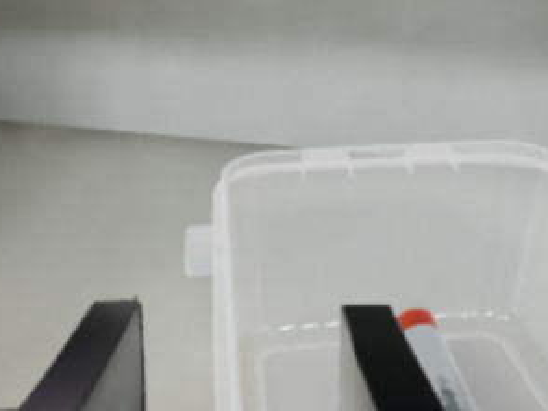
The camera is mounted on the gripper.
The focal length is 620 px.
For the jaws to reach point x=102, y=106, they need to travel 117 mm to the left, 4 mm up and 364 mm forward.
